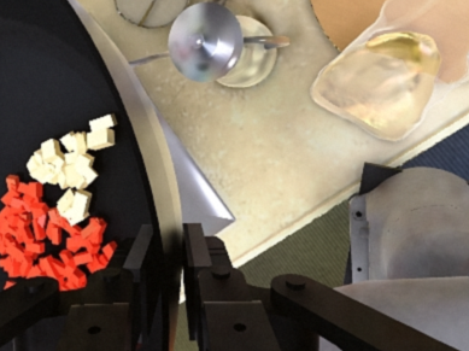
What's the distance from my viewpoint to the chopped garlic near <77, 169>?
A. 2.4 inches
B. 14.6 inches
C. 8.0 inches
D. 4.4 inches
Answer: C.
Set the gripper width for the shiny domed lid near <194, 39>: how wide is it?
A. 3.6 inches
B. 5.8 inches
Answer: A.
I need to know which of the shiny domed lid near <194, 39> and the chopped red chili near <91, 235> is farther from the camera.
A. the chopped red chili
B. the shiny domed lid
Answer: B.
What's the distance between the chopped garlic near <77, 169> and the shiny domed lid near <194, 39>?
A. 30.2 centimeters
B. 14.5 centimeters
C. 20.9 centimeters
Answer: A.
